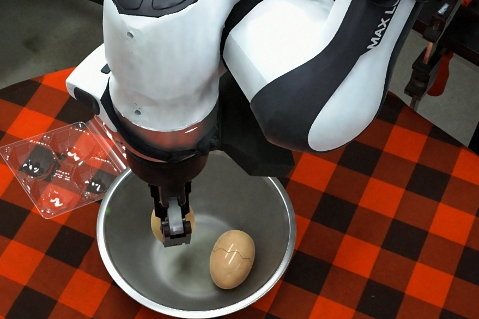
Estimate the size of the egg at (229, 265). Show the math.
True size ≈ 6.2 cm
Endpoints: (222, 288), (241, 230)
Apparent size = √((241 − 222)² + (288 − 230)²) = 61 px
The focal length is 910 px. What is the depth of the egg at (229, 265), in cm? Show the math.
Depth = focal length × true size / apparent size = 910 × 6.2 / 61 = 92.5 cm
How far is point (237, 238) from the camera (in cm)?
92.9
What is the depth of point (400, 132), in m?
1.058
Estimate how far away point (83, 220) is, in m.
0.992
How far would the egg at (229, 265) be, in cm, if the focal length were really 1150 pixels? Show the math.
Depth = focal length × true size / apparent size = 1150 × 6.2 / 61 = 116.9 cm
